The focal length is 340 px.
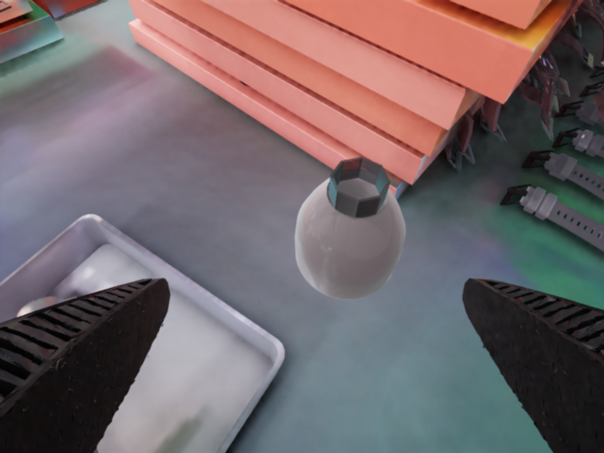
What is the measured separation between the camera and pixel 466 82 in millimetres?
159

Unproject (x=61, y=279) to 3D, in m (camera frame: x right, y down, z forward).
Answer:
(-0.156, 0.035, 0.223)

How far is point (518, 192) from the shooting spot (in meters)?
0.26

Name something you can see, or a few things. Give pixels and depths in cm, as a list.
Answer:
- watch [552,163]: 26.9 cm
- bottle [359,263]: 18.3 cm

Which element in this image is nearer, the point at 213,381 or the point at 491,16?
the point at 491,16

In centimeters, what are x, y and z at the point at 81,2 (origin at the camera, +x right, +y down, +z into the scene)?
(-27.1, -27.5, 42.2)

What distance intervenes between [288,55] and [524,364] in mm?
230

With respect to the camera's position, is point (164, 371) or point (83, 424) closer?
point (83, 424)

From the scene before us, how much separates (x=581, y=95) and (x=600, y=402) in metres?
0.37

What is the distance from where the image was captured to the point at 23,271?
20.2cm

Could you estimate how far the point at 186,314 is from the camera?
0.695 feet

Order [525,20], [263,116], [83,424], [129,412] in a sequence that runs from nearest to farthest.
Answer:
[83,424]
[525,20]
[129,412]
[263,116]

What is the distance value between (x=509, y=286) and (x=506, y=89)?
97 mm

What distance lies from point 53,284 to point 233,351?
12.6 cm

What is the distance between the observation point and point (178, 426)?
0.18 metres

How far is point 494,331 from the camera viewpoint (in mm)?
94

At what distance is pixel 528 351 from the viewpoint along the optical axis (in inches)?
3.17

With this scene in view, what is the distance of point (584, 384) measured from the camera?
6.5cm
